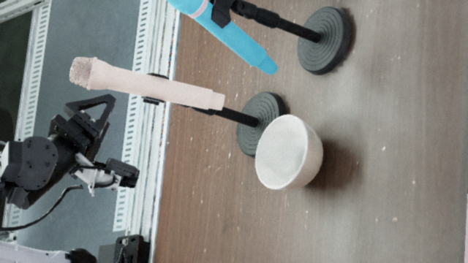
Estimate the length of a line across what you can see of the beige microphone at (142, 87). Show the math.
Real size: about 23.4 cm
Opposite edges: (71, 67), (221, 109)
Size in pixels = sqrt((221 - 71)^2 + (109 - 67)^2) = 156 px
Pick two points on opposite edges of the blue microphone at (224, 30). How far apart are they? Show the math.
Real size: about 3.3 cm
Opposite edges: (219, 39), (232, 21)
Size in pixels = sqrt((232 - 219)^2 + (39 - 21)^2) = 22 px
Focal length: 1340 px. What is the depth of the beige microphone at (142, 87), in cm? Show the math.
Depth = focal length * real size / size in pixels = 1340 * 23.4 / 156 = 201.0 cm
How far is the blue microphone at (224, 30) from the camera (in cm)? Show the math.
Depth = focal length * real size / size in pixels = 1340 * 3.3 / 22 = 201.0 cm
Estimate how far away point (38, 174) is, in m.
1.812
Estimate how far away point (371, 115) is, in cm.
199.0
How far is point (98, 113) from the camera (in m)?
2.576
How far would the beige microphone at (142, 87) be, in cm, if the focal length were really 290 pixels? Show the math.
Depth = focal length * real size / size in pixels = 290 * 23.4 / 156 = 43.5 cm
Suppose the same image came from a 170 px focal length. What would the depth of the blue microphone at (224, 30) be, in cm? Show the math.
Depth = focal length * real size / size in pixels = 170 * 3.3 / 22 = 25.5 cm
